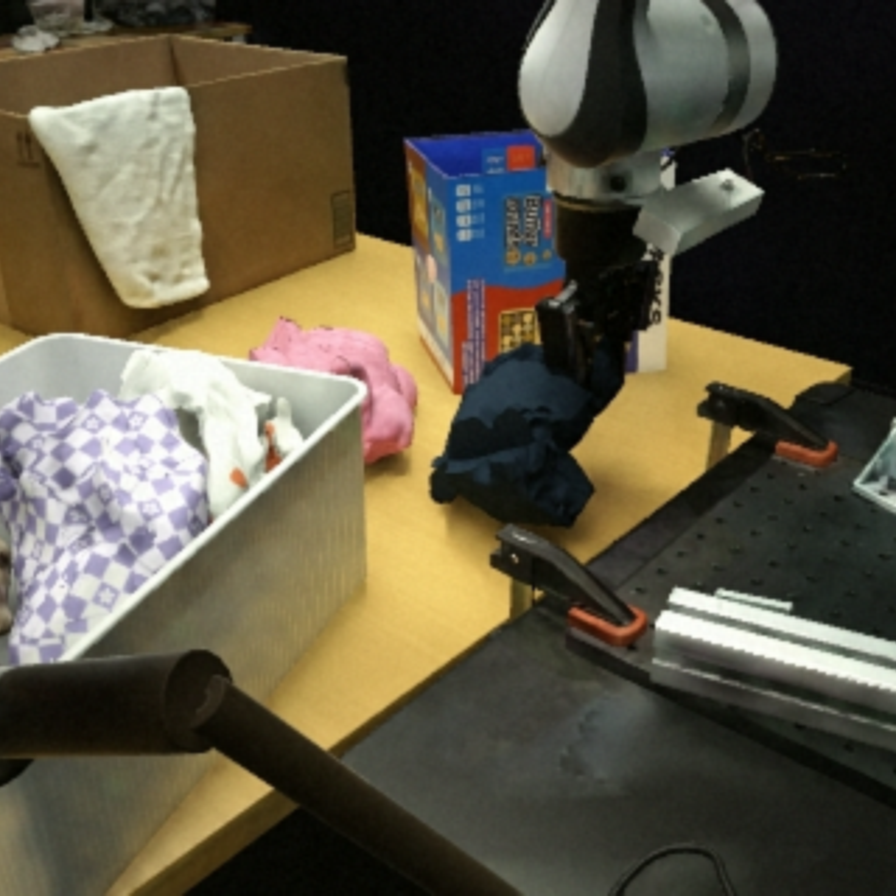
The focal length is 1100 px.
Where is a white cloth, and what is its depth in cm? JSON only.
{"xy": [127, 152], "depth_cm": 119.7}
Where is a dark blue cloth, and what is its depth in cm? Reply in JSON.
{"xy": [502, 446], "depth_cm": 86.2}
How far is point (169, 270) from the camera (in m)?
1.290
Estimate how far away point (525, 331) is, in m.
1.131
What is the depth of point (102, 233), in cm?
119.2
